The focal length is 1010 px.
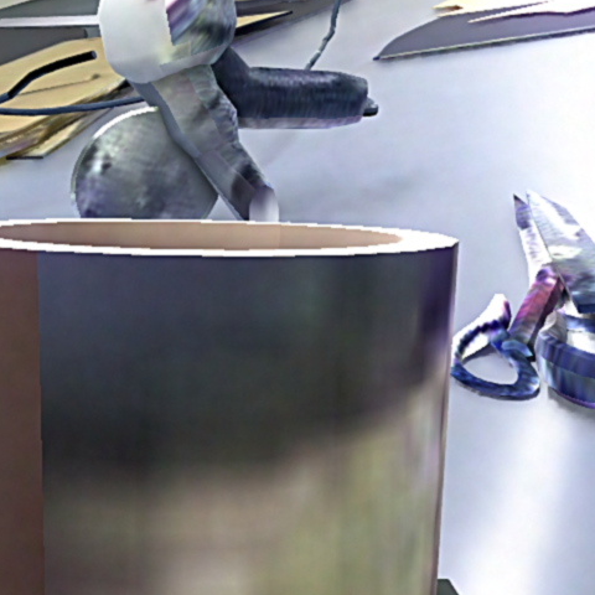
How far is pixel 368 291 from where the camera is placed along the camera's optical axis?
8.5 cm

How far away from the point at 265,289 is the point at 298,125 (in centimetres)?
68.1

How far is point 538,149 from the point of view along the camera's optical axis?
84.7 cm

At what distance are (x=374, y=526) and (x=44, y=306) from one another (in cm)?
3.6

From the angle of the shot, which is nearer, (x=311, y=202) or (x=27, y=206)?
(x=311, y=202)

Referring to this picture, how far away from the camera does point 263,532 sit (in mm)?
84

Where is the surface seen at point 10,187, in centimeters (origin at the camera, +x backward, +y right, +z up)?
(-106.5, -30.9, 11.8)

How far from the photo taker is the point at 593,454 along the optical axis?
42.6 cm

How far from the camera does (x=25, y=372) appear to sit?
0.262 ft

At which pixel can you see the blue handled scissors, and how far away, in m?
[548, 234], 0.623 m

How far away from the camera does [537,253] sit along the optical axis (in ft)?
2.054

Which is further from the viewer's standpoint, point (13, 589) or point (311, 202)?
point (311, 202)

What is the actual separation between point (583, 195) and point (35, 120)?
78.5 centimetres

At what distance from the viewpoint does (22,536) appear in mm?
83

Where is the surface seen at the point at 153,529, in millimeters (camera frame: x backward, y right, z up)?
(-82, -12, -19)

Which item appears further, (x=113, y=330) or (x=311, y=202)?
(x=311, y=202)

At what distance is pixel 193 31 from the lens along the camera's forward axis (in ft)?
2.161
